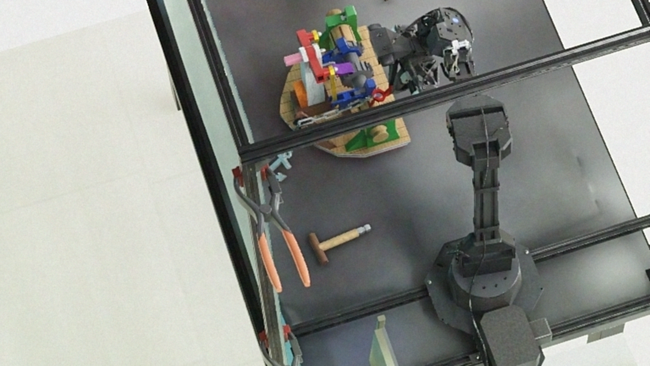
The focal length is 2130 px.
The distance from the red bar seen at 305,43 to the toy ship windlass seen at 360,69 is 0.14 m.
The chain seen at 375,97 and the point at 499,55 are 0.34 m apart.
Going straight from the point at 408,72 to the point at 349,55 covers 0.22 m.
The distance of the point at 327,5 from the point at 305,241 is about 0.52 m.
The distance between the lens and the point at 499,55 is 4.21 m.
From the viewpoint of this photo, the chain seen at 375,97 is 4.00 m away.
